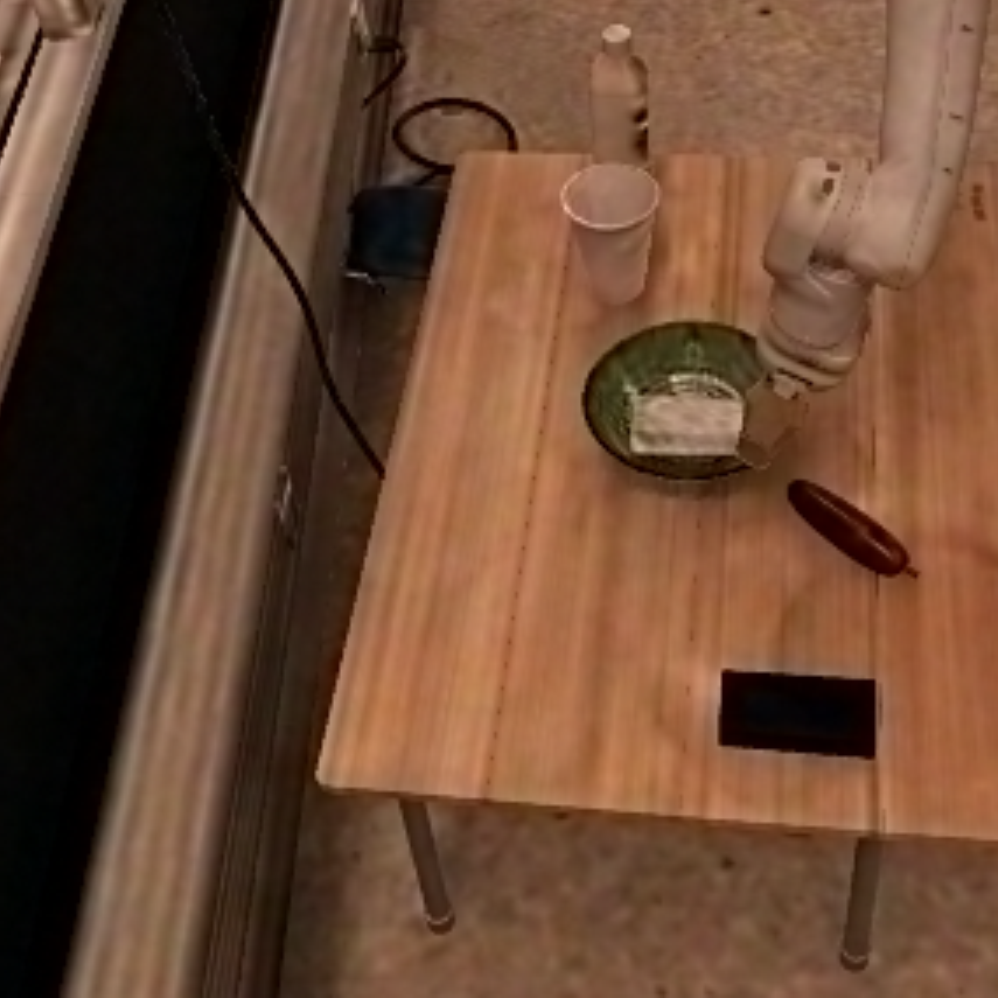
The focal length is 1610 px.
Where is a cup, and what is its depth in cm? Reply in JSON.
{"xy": [618, 211], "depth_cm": 166.9}
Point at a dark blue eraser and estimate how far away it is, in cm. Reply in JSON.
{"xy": [779, 726], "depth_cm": 130.1}
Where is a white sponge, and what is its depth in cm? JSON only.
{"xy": [712, 425], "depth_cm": 149.8}
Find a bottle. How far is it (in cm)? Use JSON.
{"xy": [618, 96], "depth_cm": 166.9}
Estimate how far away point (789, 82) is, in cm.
260.9
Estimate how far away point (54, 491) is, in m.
1.391
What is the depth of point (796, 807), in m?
1.283
